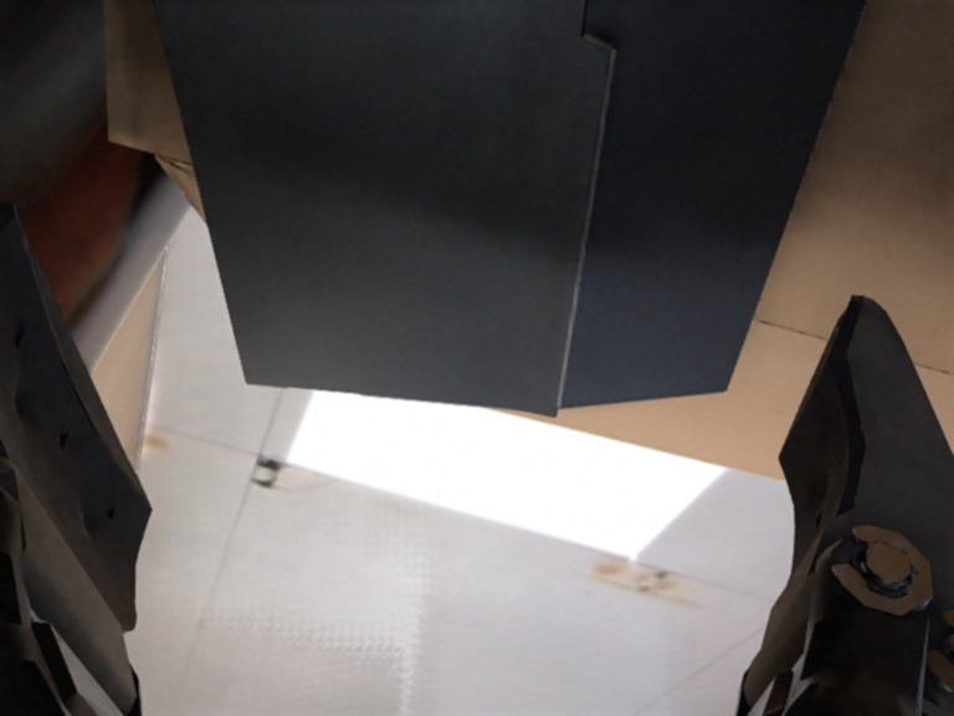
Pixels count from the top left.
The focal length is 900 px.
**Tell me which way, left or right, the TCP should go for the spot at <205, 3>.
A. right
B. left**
B. left

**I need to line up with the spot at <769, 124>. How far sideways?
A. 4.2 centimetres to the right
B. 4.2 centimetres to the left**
A. 4.2 centimetres to the right

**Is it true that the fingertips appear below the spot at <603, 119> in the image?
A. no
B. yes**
B. yes

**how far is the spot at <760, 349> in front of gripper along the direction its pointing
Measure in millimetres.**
16 millimetres

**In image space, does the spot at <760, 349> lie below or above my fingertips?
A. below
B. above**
A. below

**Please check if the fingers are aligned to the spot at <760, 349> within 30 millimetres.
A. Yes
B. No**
B. No

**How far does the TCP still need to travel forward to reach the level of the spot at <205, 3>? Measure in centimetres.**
0.8 centimetres

